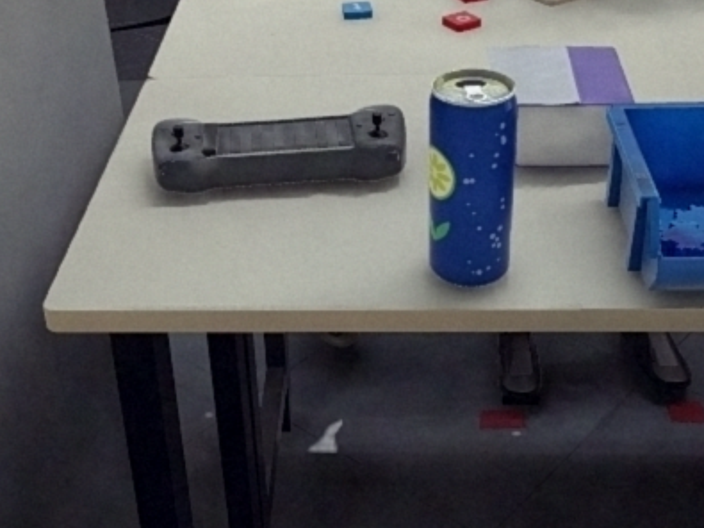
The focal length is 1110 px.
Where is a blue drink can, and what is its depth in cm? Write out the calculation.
Pixel: (474, 109)
Edges: (469, 286), (474, 69)
Apparent size = √((474 − 469)² + (286 − 69)²) = 217 px
Real size ≈ 15.0 cm
Depth = focal length × real size ÷ apparent size = 1110 × 15.0 ÷ 217 = 76.7 cm
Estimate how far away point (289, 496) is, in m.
1.666
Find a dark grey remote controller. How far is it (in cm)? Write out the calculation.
Pixel: (264, 145)
Edges: (151, 158), (406, 141)
Apparent size = √((406 − 151)² + (158 − 141)²) = 256 px
Real size ≈ 20.7 cm
Depth = focal length × real size ÷ apparent size = 1110 × 20.7 ÷ 256 = 89.8 cm
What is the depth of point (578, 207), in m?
0.870
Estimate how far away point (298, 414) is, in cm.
182.6
